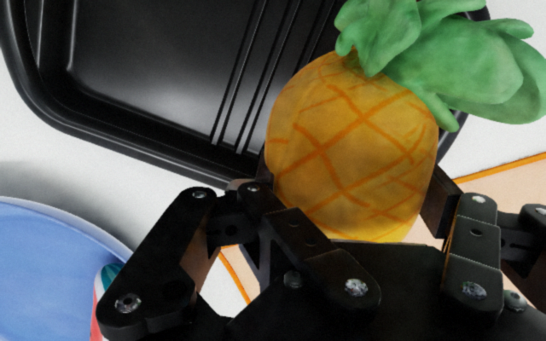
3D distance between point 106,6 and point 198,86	6.7 cm
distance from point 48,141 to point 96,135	6.5 cm
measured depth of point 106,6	19.2 cm
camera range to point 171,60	20.4 cm
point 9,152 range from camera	24.1 cm
